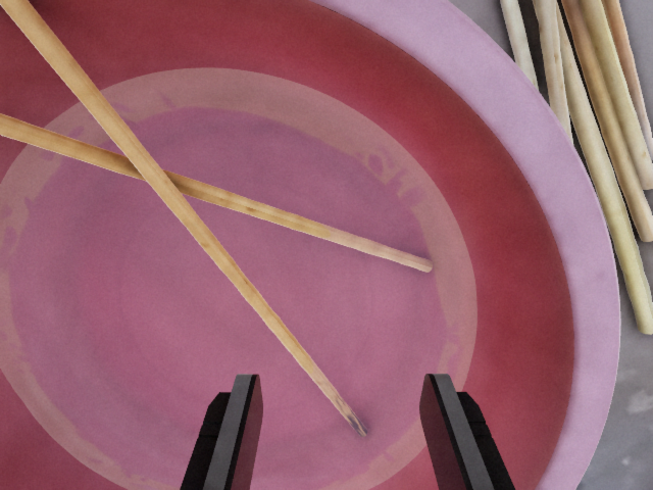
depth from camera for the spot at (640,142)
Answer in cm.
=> 28.1
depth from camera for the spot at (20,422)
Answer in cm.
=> 30.4
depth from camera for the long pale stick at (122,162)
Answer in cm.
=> 20.1
